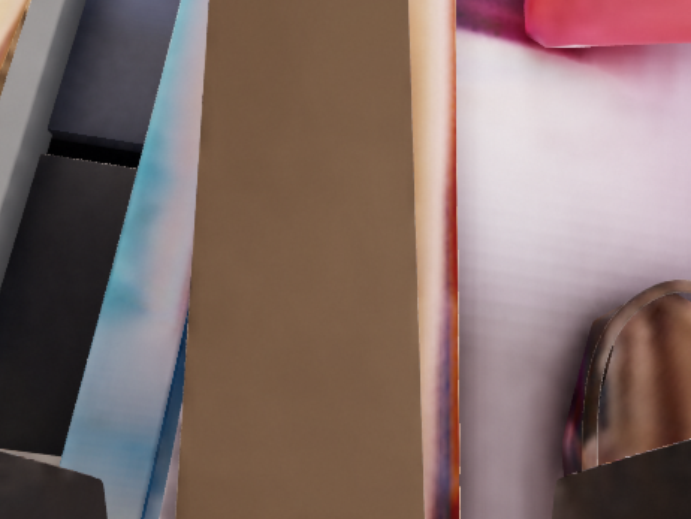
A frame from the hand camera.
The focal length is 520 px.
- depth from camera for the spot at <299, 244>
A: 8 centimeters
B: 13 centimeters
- B
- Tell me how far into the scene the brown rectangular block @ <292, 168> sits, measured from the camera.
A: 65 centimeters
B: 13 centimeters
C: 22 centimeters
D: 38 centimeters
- B
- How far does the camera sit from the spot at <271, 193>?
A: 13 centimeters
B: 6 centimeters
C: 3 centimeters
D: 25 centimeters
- A
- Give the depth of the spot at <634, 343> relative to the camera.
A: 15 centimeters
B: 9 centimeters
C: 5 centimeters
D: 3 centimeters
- A
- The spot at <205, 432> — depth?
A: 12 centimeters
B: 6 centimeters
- A
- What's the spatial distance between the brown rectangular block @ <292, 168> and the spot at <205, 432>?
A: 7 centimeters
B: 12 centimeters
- A
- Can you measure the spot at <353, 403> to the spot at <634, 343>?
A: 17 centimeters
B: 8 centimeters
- B
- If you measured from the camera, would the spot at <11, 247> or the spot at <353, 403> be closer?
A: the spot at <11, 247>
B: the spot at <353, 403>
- B
